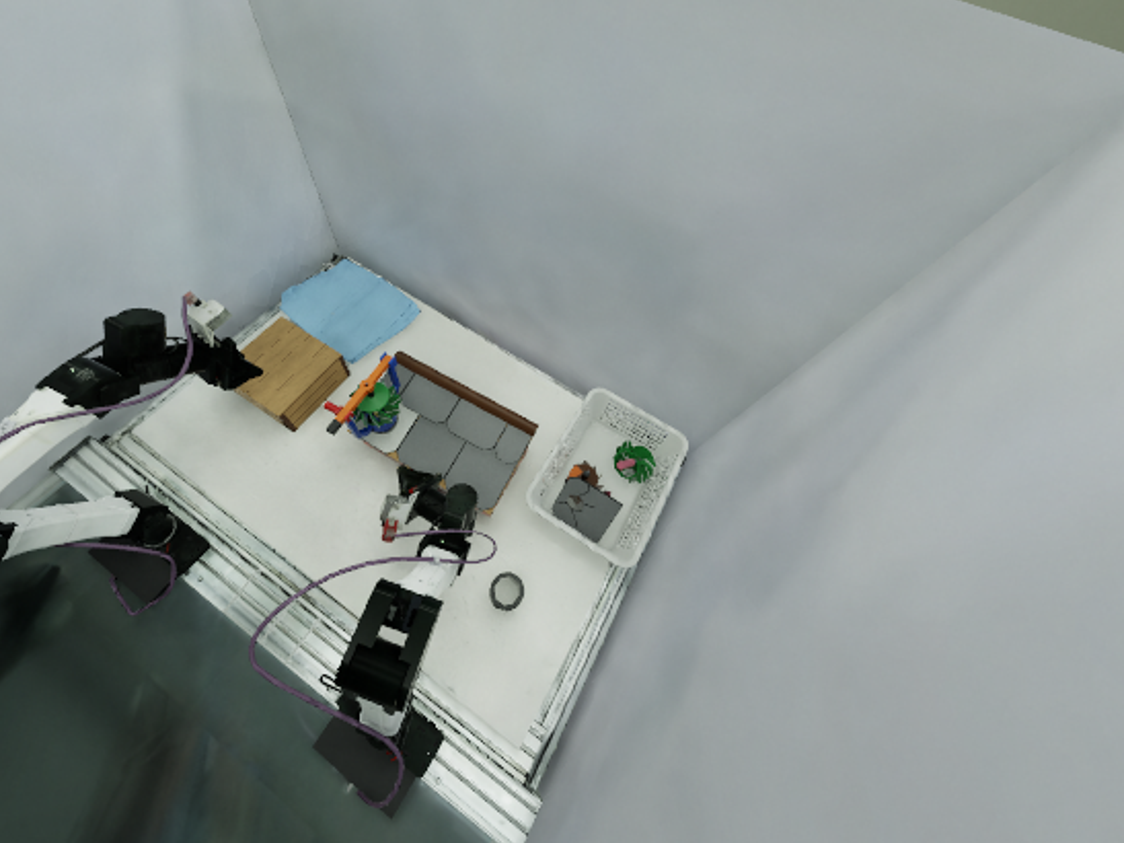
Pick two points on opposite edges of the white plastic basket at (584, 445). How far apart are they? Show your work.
True span ≈ 26.2 cm
Edges: (559, 442), (661, 507)
Span in the image = sqrt((661 - 559)^2 + (507 - 442)^2) = 121 px
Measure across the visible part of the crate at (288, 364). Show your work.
True span ≈ 20.9 cm
Edges: (262, 411), (313, 337)
Span in the image = sqrt((313 - 262)^2 + (411 - 337)^2) = 90 px
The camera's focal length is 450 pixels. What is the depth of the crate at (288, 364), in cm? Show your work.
Depth = focal length * true span / span in the image = 450 * 20.9 / 90 = 104.5 cm
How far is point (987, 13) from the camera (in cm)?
40.2
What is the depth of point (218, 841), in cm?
73.0
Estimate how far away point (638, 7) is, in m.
0.541
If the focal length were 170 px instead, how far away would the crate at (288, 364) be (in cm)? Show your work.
Depth = focal length * true span / span in the image = 170 * 20.9 / 90 = 39.5 cm
